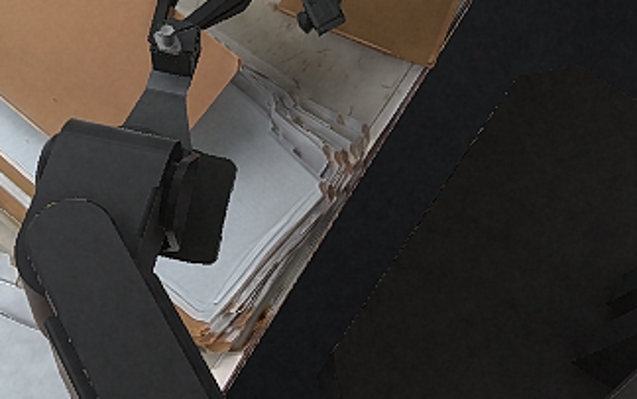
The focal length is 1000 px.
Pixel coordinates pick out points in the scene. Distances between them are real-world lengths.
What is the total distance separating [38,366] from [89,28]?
0.275 metres

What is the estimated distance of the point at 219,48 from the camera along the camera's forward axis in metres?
0.786

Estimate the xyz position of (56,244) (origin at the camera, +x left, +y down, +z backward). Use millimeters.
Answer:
(120, 20, -450)

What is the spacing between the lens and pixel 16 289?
0.806 m

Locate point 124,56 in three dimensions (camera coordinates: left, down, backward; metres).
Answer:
(0.154, -0.114, -0.793)

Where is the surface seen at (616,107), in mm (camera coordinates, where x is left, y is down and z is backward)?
(-413, -128, -1459)

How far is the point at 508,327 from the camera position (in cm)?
134.8

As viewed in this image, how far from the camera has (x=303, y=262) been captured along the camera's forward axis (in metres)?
0.840

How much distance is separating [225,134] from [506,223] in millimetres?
654

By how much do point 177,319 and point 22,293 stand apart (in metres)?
0.403

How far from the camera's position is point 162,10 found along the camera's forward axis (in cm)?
78.6

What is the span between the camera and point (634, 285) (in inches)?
50.90

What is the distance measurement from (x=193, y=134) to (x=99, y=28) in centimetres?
11.4

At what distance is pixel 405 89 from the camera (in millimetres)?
896

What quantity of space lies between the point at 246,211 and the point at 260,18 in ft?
0.623

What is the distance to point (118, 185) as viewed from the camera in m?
0.483

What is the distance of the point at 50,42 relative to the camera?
2.623 feet

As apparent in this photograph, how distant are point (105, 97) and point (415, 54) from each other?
27.9 centimetres
